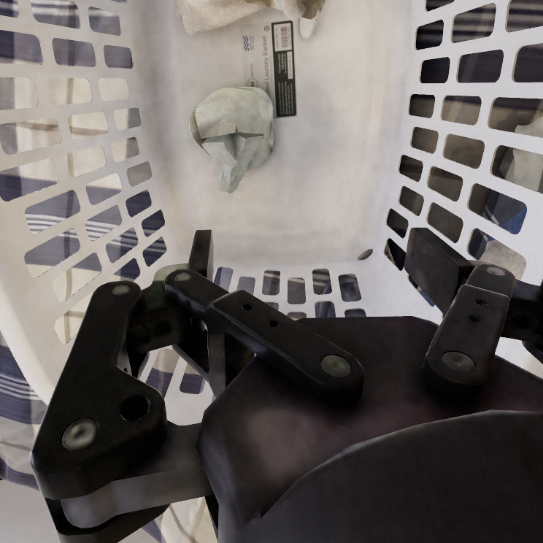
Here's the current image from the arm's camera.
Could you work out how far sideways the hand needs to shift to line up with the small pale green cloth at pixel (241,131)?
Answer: 2.6 centimeters to the left
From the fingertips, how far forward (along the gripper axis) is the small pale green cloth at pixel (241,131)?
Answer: About 23.8 centimeters
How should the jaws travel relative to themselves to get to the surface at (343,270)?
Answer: 10.5 centimeters to the right, then 16.4 centimeters down, then 24.9 centimeters forward
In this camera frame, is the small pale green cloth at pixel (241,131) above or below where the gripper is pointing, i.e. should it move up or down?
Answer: Up
